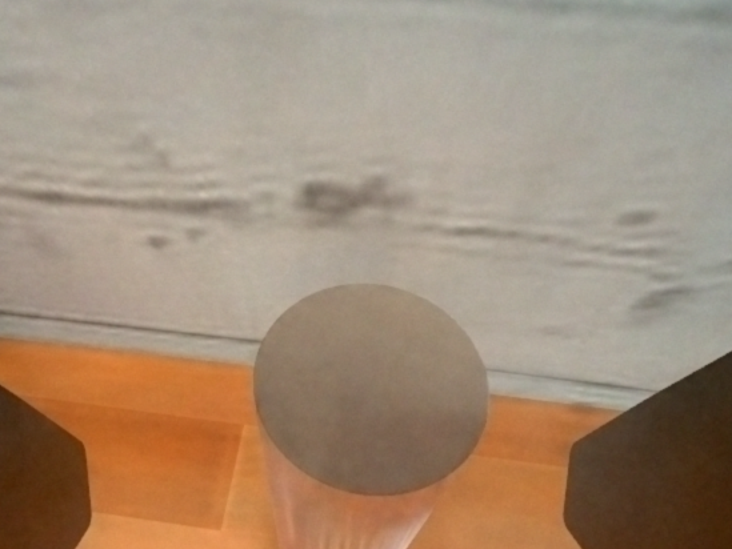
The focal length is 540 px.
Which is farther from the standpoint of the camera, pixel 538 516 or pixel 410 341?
pixel 538 516

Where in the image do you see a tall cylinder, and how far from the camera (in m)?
(400, 437), 0.063 m

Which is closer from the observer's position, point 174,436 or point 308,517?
point 308,517

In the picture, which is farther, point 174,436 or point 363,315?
point 174,436

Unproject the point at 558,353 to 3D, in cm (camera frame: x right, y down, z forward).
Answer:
(5.1, 2.1, 14.9)

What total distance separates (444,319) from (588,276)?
63mm

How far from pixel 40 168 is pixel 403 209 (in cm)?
7.6

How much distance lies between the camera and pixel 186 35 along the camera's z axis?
0.084m

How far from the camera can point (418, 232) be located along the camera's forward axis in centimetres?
11.6

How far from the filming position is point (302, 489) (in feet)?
0.210

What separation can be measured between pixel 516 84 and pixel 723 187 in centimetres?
4.4

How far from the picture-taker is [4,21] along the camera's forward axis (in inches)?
3.28

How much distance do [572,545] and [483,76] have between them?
12.1cm

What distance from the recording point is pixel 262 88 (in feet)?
0.300

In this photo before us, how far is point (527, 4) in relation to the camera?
80 mm

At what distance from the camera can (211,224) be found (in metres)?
0.118

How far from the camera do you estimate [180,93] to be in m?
0.093

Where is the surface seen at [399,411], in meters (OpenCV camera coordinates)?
(0.004, 0.016, 0.065)
